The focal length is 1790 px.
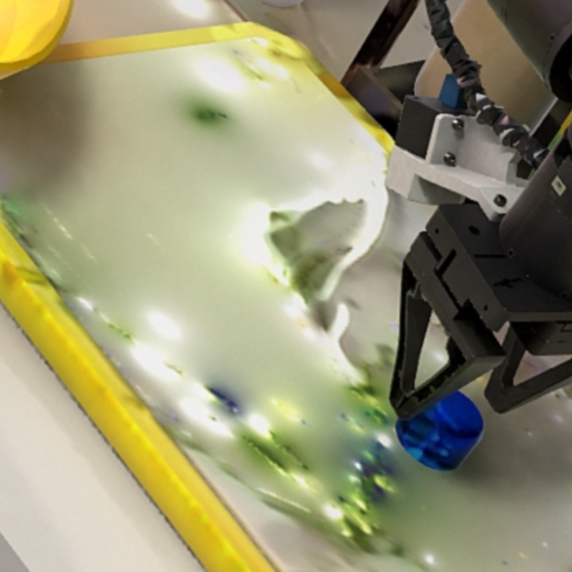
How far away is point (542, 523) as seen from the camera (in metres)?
0.835

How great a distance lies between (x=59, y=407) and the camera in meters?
0.778

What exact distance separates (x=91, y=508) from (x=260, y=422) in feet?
0.309

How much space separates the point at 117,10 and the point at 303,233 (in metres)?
0.202

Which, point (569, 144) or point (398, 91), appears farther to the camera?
point (398, 91)

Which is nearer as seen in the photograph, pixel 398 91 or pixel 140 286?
pixel 140 286

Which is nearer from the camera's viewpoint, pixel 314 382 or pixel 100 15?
pixel 314 382

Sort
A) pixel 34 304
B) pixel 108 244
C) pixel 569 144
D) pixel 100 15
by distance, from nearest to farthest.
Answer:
1. pixel 569 144
2. pixel 34 304
3. pixel 108 244
4. pixel 100 15

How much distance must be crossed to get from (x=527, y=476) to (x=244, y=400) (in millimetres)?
149

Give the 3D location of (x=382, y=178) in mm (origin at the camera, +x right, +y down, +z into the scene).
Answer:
(53, -59, 986)

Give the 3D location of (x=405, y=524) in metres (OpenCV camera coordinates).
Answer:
(0.053, 0.106, 0.793)

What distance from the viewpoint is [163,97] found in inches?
37.30

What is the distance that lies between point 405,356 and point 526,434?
0.109 meters

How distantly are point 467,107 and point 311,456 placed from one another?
17.7 cm

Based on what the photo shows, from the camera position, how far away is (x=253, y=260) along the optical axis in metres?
0.881

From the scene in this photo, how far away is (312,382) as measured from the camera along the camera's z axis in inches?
32.85

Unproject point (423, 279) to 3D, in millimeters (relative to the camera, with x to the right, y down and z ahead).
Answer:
(59, -3, 771)

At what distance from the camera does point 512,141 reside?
2.587ft

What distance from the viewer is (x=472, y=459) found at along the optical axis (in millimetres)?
847

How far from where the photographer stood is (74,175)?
0.866 metres

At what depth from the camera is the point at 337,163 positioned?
3.205 ft

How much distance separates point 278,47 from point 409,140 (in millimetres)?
225

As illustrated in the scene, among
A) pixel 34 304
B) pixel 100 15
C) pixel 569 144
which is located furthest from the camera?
pixel 100 15
